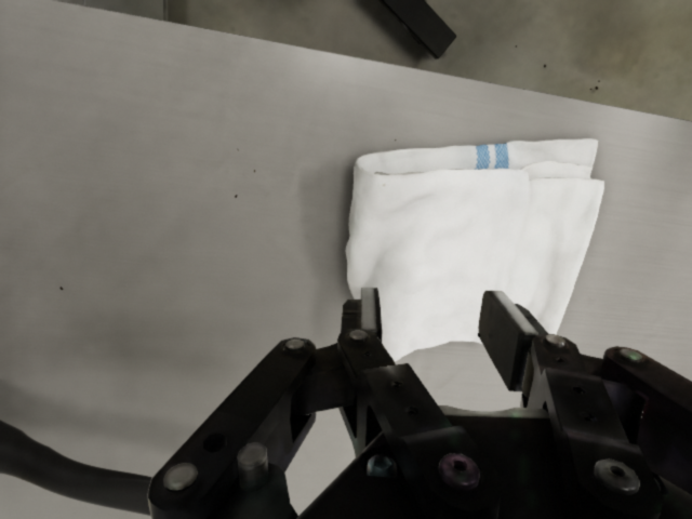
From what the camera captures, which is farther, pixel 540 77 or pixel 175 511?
pixel 540 77

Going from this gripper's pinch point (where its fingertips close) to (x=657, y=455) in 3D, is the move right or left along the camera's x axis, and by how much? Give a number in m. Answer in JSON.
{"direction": "right", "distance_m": 0.045}

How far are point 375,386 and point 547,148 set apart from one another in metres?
0.268

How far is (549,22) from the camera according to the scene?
44.11 inches

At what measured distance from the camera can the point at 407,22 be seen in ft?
3.327

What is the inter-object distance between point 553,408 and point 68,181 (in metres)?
0.303

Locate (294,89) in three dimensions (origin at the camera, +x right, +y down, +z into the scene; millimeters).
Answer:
(-33, -109, 264)

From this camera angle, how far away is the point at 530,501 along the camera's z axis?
0.073 metres

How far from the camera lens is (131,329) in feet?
1.047

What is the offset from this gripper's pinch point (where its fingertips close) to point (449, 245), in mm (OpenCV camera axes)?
(39, -30, 119)

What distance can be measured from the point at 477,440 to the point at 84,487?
0.944 feet

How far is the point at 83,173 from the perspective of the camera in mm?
270

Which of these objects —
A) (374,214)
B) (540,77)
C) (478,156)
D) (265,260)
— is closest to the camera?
(374,214)

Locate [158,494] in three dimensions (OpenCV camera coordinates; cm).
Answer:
(-3.2, 4.1, 7.1)

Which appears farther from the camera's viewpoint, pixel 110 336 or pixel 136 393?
pixel 136 393

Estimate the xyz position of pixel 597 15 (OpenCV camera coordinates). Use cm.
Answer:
(68.8, -66.7, 112.8)

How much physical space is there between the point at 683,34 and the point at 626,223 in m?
1.274

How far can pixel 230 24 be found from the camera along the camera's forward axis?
103.7 centimetres

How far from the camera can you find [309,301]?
1.074 ft

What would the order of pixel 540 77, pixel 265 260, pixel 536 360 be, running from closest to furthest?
pixel 536 360
pixel 265 260
pixel 540 77

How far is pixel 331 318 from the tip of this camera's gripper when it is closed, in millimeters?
174

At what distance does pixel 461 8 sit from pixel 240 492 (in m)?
1.267

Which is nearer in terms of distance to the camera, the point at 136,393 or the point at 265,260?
the point at 265,260

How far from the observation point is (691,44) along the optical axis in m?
1.188

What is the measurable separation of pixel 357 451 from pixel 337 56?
0.234 metres

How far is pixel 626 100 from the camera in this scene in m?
1.230

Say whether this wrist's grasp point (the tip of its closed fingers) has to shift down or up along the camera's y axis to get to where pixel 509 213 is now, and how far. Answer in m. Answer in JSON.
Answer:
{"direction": "up", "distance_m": 0.054}
